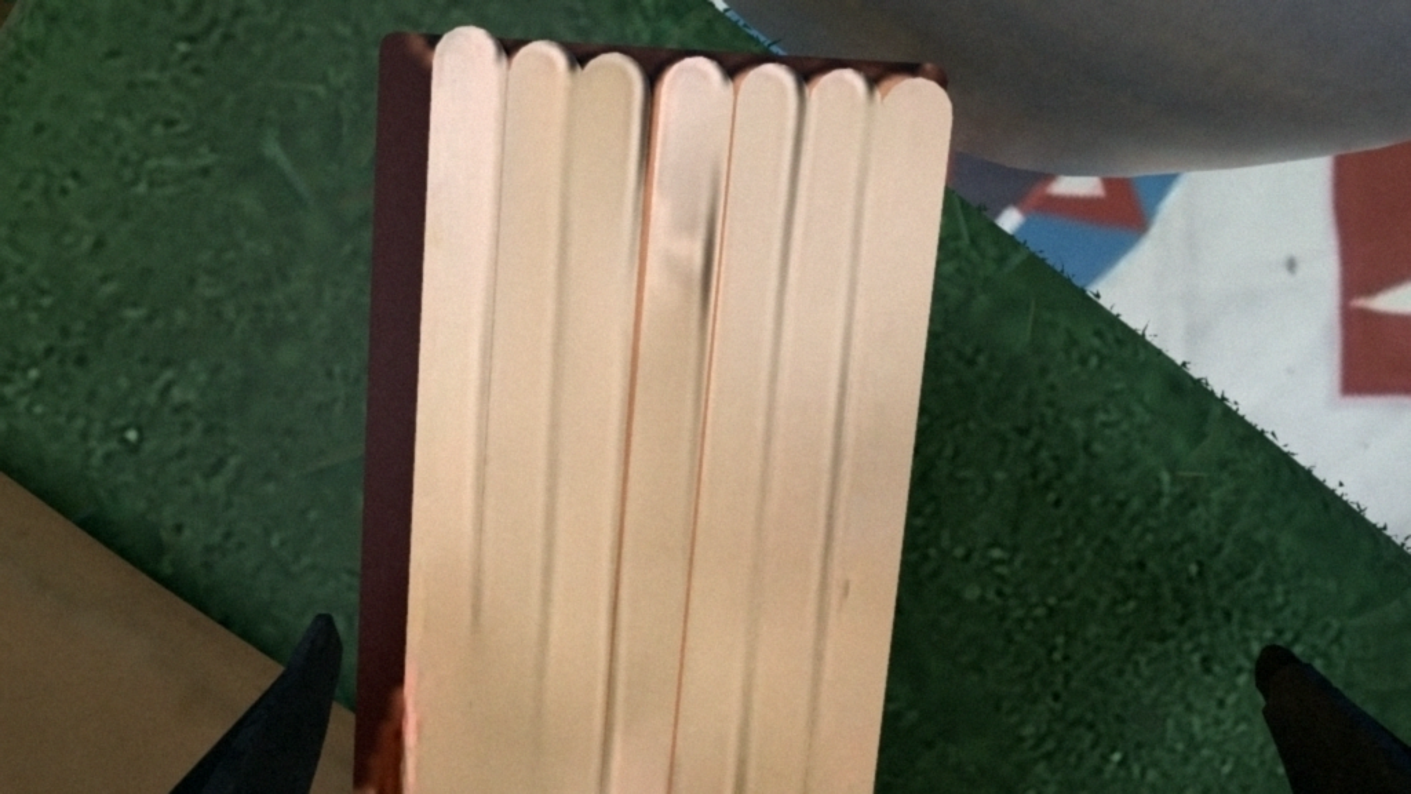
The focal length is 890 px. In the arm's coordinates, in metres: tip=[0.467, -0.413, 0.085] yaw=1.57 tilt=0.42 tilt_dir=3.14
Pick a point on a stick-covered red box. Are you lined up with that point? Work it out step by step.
Stick-covered red box: pixel (764, 276)
Where the gripper would land: (765, 532)
Error right in the picture ≈ 0.000 m
Error up in the picture ≈ 0.033 m
Picture right, in the arm's axes = (cos(yaw), sin(yaw)) = (cos(1.57), sin(1.57)) = (0.001, 1.000)
Picture up, in the arm's axes = (-sin(yaw), cos(yaw)) = (-1.000, 0.001)
Move = error right × picture right + error up × picture up = 0.000 × (0.001, 1.000) + 0.033 × (-1.000, 0.001) = (-0.033, 0.000) m
New position = tip + move = (0.467, -0.413) + (-0.033, 0.000) = (0.434, -0.413) m
Length of the move = √((-0.033)² + 0.000²) = 0.033 m
Lined up (within 0.02 m)? 0.033 ≥ 0.02, so no
